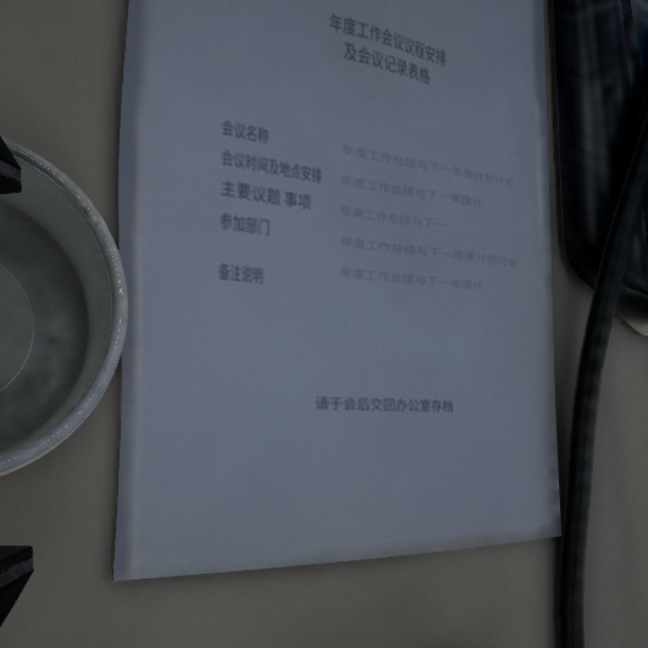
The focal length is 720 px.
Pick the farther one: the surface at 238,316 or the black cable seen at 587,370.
the black cable seen at 587,370
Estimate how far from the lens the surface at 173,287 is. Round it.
27 cm
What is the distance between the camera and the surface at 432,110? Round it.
34 cm
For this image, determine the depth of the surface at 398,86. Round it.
33 cm
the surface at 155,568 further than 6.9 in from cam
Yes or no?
yes
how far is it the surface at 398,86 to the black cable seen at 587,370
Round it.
16 cm
